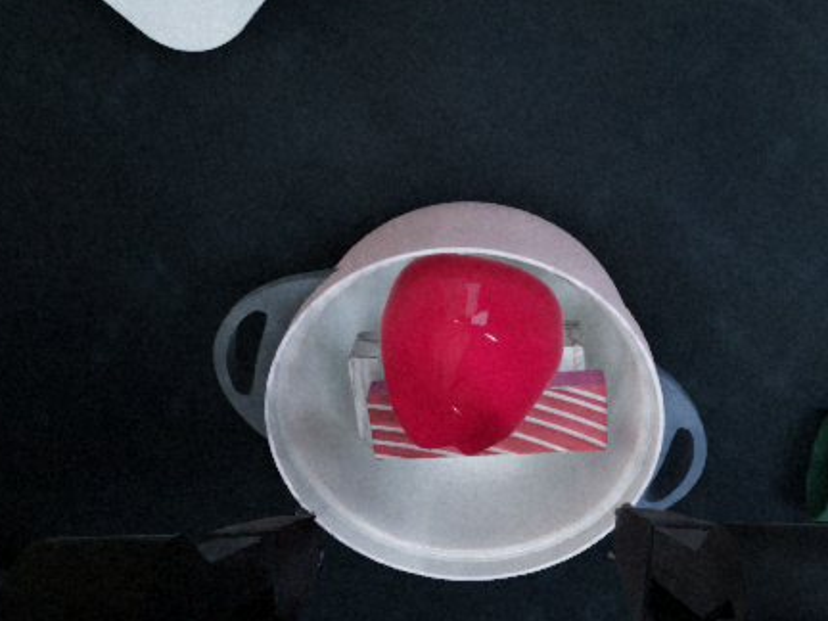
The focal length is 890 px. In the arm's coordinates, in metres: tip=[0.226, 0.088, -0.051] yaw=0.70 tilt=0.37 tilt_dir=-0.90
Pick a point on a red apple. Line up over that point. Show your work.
Red apple: pixel (437, 363)
Spot straight below the gripper: (472, 422)
Gap right in the image ≈ -0.009 m
Gap up in the image ≈ 0.016 m
Image right, in the arm's axes = (cos(yaw), sin(yaw)) = (cos(0.70), sin(0.70)) = (0.765, 0.644)
Image up, in the arm's axes = (-sin(yaw), cos(yaw)) = (-0.644, 0.765)
Move = gap right * image right + gap up * image up = -0.009 * (0.765, 0.644) + 0.016 * (-0.644, 0.765) = (-0.017, 0.006) m
New position = tip + move = (0.226, 0.088) + (-0.017, 0.006) = (0.209, 0.094) m
Distance to move = sqrt((-0.017)^2 + 0.006^2) = 0.018 m
Lined up before moving (within 0.02 m)? 0.018 < 0.02, so yes
